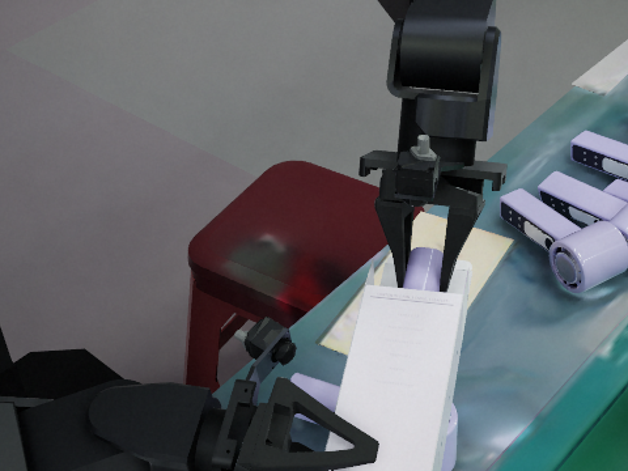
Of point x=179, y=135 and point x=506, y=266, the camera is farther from point x=179, y=135.
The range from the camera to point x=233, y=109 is 2.73m.
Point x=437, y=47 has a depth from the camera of 0.79m.
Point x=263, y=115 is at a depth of 2.70m.
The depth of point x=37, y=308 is 2.25m.
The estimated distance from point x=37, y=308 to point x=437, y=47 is 1.61m.
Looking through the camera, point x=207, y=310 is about 1.70m away.
